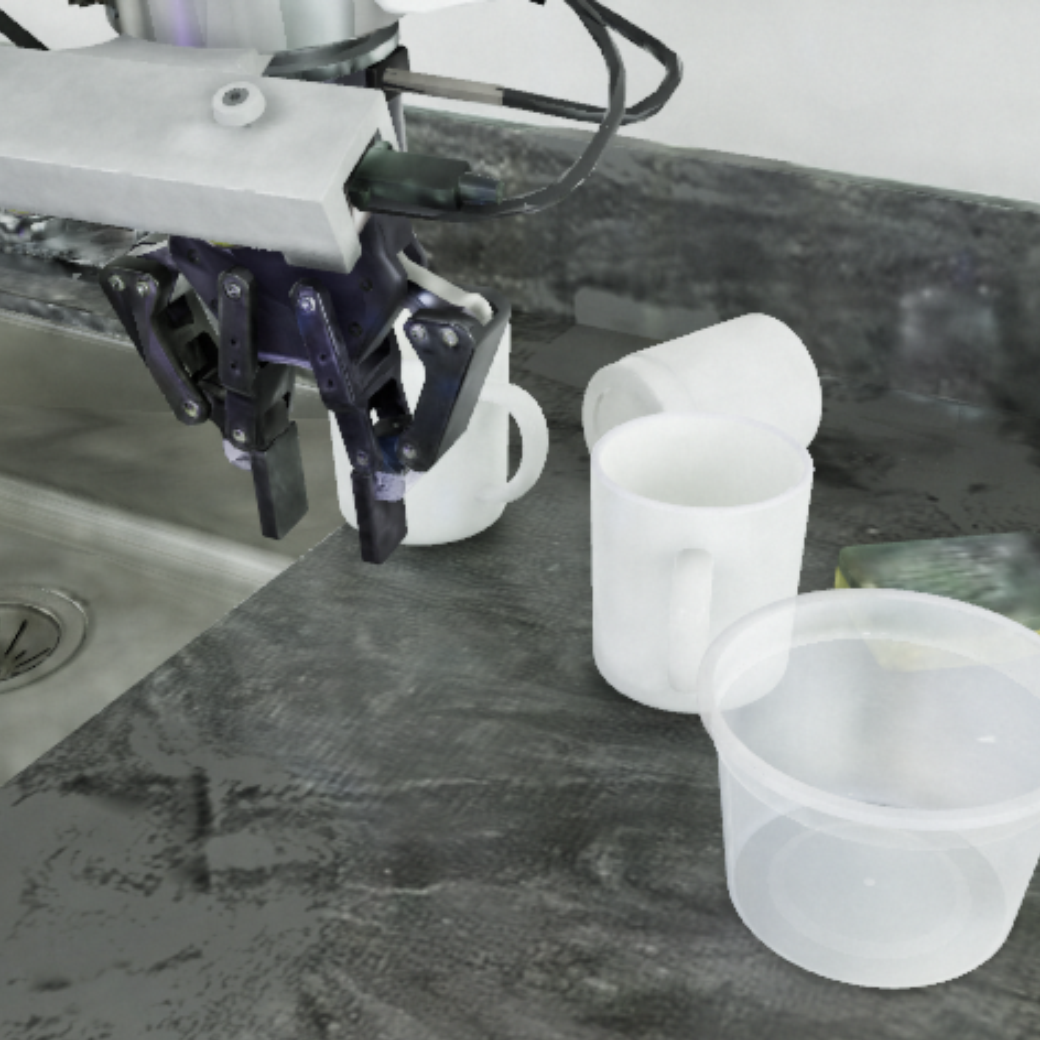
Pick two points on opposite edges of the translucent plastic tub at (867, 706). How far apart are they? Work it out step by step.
Real size ≈ 12.7 cm
Edge pixels: (900, 590), (900, 986)
Size in pixels = 986 − 590 = 396 px
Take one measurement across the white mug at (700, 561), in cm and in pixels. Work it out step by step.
Real size ≈ 7.4 cm
Edge pixels: (593, 561), (801, 561)
Size in pixels = 801 − 593 = 208 px
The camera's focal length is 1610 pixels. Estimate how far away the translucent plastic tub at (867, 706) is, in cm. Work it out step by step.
Distance from the camera = focal length × real size / size in pixels = 1610 × 12.7 / 396 = 51.6 cm
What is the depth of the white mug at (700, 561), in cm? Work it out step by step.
Distance from the camera = focal length × real size / size in pixels = 1610 × 7.4 / 208 = 57.3 cm
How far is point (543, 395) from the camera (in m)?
0.827
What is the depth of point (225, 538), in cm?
94.6
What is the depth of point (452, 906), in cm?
50.8
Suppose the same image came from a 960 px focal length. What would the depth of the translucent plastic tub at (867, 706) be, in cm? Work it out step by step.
Distance from the camera = focal length × real size / size in pixels = 960 × 12.7 / 396 = 30.8 cm
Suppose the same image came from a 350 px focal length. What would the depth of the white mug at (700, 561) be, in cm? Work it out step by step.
Distance from the camera = focal length × real size / size in pixels = 350 × 7.4 / 208 = 12.5 cm
